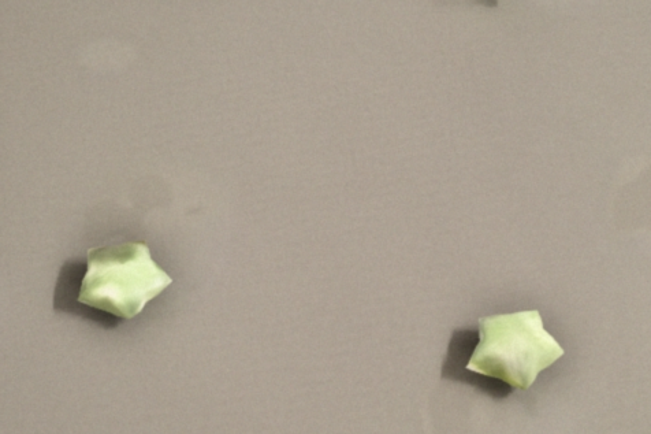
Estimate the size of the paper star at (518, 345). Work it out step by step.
Real size: about 1.4 cm
Edges: (480, 331), (555, 360)
Size in pixels = sqrt((555 - 480)^2 + (360 - 331)^2) = 80 px
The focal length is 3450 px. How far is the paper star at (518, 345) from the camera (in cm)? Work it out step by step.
Depth = focal length * real size / size in pixels = 3450 * 1.4 / 80 = 60.4 cm
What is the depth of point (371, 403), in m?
0.59
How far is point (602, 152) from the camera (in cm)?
62.1
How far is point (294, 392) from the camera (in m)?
0.59
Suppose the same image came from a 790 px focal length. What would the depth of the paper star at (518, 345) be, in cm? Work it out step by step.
Depth = focal length * real size / size in pixels = 790 * 1.4 / 80 = 13.8 cm
